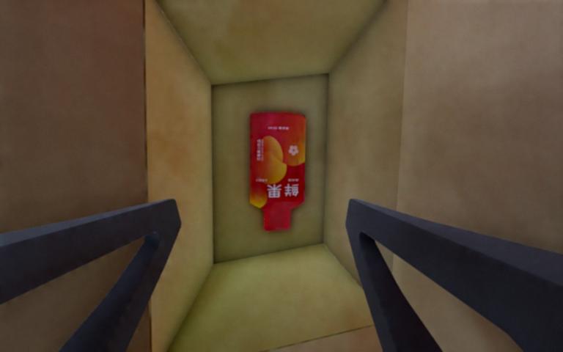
Relative to pixel (37, 171), the red sachet at (269, 172) is further back by 15 centimetres.
From pixel (37, 171) to the red sachet at (269, 172) it is 17 centimetres.
Looking at pixel (472, 56) and pixel (285, 130), what sits nearer the lens is pixel (472, 56).
The vector from pixel (63, 51) to pixel (37, 91) has a length of 2 centimetres.
Pixel (63, 51) appears at a camera distance of 8 centimetres.
By my estimate, pixel (185, 30) is 14 centimetres from the camera.
A string stretched from pixel (285, 130) to pixel (185, 30) would measure 12 centimetres.
The straight-line distance between pixel (472, 56) and pixel (366, 324) is 15 centimetres.
